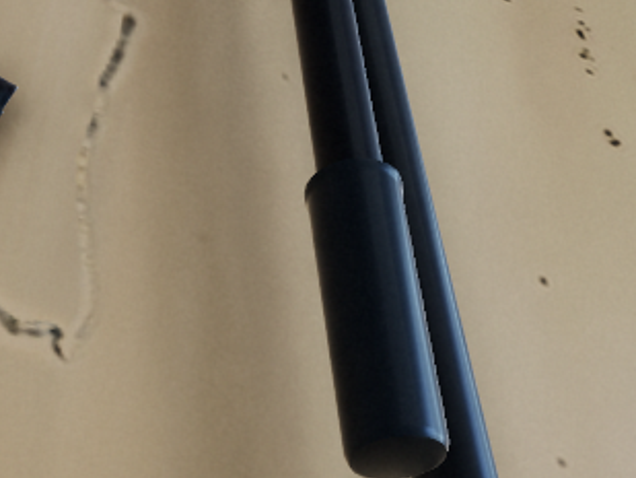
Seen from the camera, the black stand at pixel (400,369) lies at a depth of 233mm.
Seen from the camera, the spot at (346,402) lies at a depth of 234mm.
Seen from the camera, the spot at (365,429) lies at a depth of 227mm.
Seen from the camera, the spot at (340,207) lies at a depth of 257mm.
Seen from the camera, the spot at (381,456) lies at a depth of 229mm.
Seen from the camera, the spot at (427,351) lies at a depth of 240mm.
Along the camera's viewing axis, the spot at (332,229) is 255mm out.
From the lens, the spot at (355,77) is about 283mm away.
